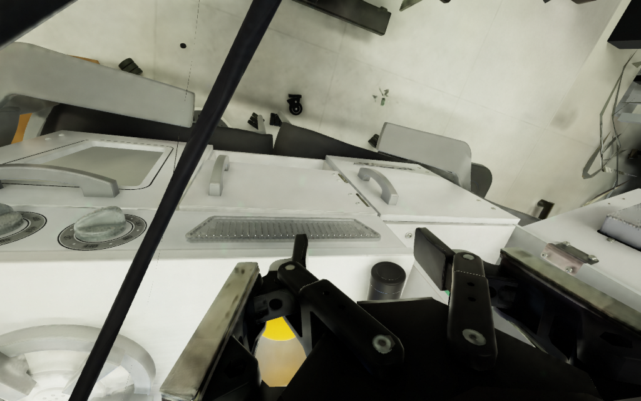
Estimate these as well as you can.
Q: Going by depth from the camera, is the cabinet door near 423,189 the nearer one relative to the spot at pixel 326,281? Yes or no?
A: no
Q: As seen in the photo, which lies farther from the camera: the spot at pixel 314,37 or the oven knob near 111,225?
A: the spot at pixel 314,37
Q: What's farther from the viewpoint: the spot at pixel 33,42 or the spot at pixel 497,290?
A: the spot at pixel 33,42
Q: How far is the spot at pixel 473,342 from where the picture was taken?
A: ~2.7 in
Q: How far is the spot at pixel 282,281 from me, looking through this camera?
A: ~4.4 in
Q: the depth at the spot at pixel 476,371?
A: ~2.6 in
